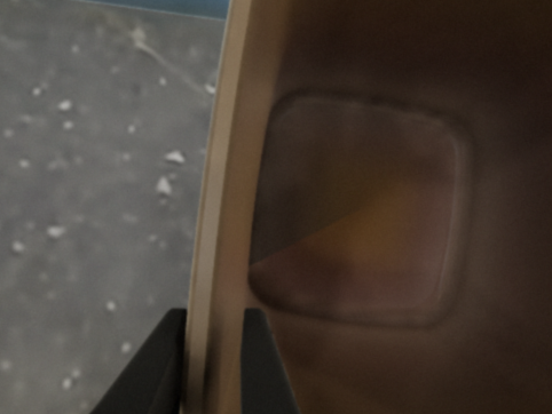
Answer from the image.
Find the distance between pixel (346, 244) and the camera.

Pixel (346, 244) sits about 0.373 metres away.

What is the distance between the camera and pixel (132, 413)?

0.081 metres, roughly.

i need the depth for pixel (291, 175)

Maybe 0.368 metres.

